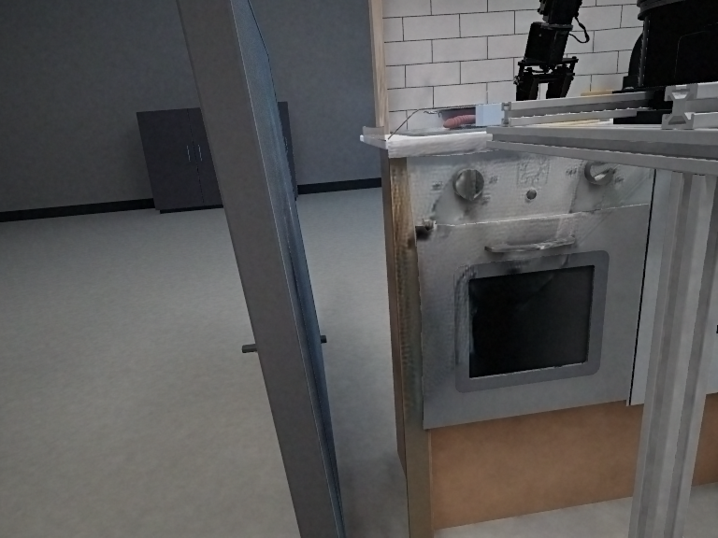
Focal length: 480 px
closer one? the gray stove knob at pixel column 467, row 179 / the spot at pixel column 183, row 448 gray stove knob at pixel column 467, row 179
Q: distance between the gray stove knob at pixel column 467, row 179 and the oven door at pixel column 574, row 288? [inches] Just the number. 9.4
Camera distance of the spot at pixel column 331, row 281? [inches] Just the number. 87.3
how far away is the oven door at pixel column 574, row 288 from the camera in this shot
[inches] Just the number. 27.2
Does the spot at pixel column 435, row 417 fall at a range of less than 10 in from the camera? Write 1 for yes and 0 for no. 0
